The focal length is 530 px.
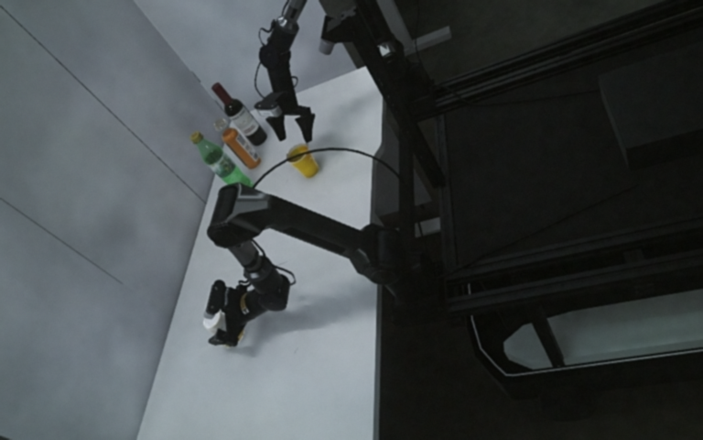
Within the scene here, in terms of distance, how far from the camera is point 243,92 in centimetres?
184.0

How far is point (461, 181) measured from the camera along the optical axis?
1.244 metres

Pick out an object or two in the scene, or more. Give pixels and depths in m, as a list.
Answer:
- orange juice bottle [239,146]: 1.596 m
- green plastic soda bottle [208,150]: 1.465 m
- dark wine bottle [246,125]: 1.667 m

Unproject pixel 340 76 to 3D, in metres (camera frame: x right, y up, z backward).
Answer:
(-0.035, 0.471, -1.752)

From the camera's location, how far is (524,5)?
2789mm

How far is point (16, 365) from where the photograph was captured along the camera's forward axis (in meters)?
1.022

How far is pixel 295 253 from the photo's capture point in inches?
53.11

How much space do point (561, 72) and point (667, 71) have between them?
27.2 centimetres

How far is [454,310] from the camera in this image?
3.361 feet

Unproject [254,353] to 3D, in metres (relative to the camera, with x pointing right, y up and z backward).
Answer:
(-0.222, -0.304, -1.215)

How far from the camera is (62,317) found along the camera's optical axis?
1135 mm

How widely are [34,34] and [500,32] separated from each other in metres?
2.191

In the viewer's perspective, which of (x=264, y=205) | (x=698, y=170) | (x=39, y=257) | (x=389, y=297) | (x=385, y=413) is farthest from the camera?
(x=389, y=297)

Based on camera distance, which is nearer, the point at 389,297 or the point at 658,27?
the point at 658,27

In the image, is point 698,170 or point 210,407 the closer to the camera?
point 698,170

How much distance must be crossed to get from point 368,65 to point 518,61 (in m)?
0.544

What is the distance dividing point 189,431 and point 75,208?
1.869 ft

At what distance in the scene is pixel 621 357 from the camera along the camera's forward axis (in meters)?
1.383
